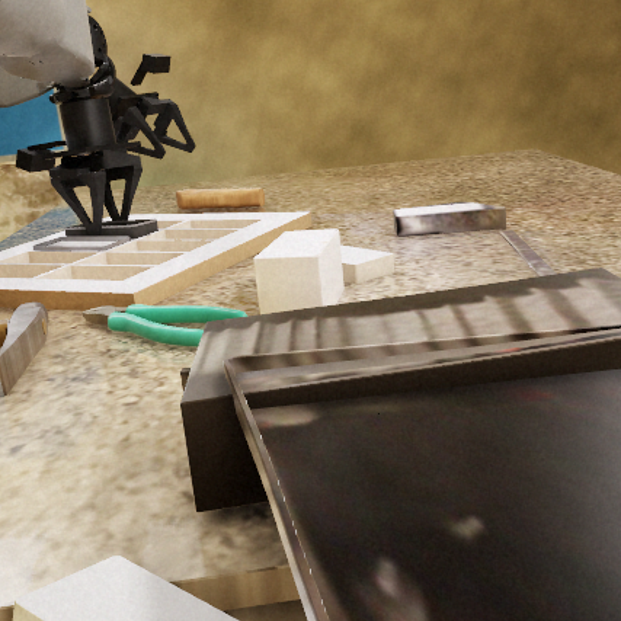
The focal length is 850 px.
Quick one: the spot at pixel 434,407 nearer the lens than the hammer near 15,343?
yes
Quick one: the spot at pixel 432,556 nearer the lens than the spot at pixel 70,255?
yes
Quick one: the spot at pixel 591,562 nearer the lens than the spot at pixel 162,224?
yes
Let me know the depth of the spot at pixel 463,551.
It's 250 millimetres away.
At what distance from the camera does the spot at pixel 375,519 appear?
Roughly 272 millimetres from the viewpoint.
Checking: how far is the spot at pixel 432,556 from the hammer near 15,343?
approx 431 millimetres
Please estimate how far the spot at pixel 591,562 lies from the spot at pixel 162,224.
Around 913 millimetres.
